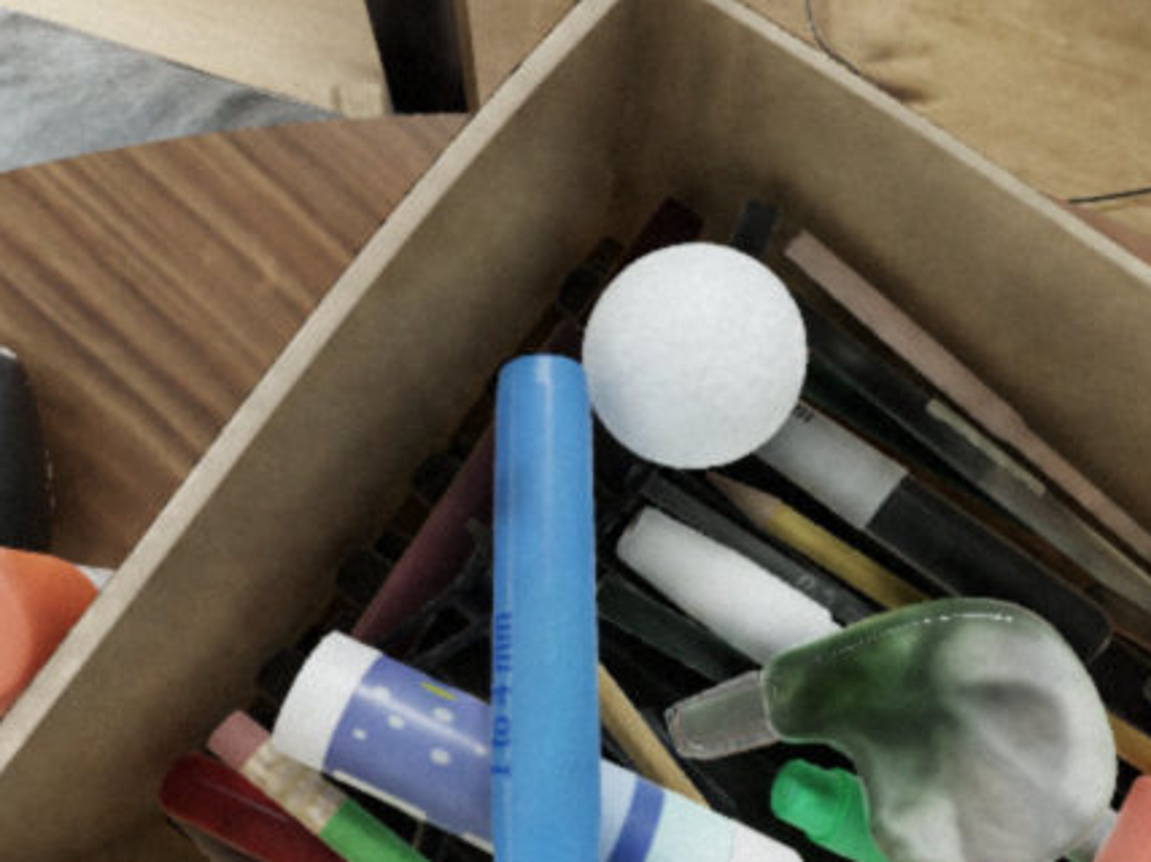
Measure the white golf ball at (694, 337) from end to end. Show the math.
Physical size: about 4.1 cm
Edges: (694, 245), (694, 468)
Size in pixels = 468 - 245 = 223 px
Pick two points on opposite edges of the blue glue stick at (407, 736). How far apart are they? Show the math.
Physical size: about 2.2 cm
Edges: (379, 797), (435, 679)
Size in pixels = sqrt((435 - 379)^2 + (797 - 679)^2) = 131 px
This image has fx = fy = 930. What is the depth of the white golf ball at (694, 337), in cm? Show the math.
Distance = focal length * physical size / size in pixels = 930 * 4.1 / 223 = 17.1 cm
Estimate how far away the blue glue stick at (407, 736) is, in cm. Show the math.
Distance = focal length * physical size / size in pixels = 930 * 2.2 / 131 = 15.6 cm
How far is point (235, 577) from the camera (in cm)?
17.3
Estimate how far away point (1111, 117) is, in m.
1.300
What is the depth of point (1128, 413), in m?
0.176
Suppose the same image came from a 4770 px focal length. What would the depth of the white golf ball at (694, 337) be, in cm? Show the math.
Distance = focal length * physical size / size in pixels = 4770 * 4.1 / 223 = 87.7 cm
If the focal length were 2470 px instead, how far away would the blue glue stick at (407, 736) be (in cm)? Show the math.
Distance = focal length * physical size / size in pixels = 2470 * 2.2 / 131 = 41.5 cm
